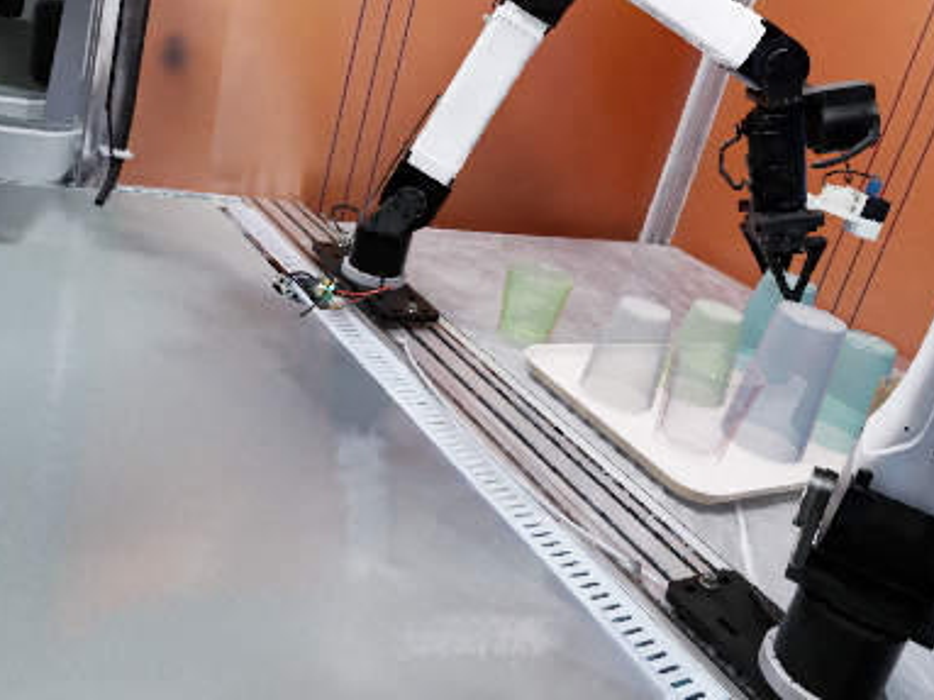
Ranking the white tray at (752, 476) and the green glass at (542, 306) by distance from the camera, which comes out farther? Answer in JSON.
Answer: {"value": "green glass"}
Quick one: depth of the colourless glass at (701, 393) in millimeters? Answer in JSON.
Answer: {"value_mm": 758}
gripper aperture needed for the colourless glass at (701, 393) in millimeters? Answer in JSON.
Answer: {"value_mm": 72}
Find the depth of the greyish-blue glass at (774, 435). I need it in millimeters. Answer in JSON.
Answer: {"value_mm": 829}
